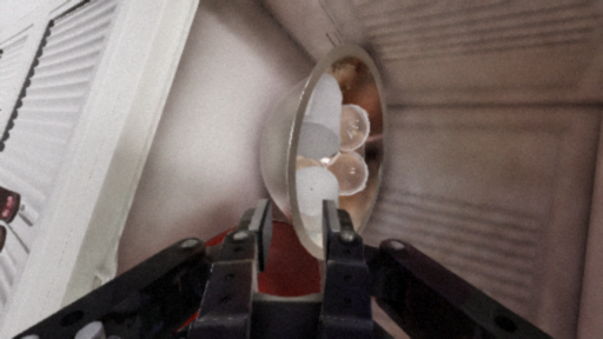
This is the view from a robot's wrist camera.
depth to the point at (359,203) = 32.0 cm.
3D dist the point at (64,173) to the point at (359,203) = 26.4 cm.
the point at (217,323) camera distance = 6.0 cm.
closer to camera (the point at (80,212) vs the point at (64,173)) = The point at (80,212).
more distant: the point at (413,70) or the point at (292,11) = The point at (413,70).
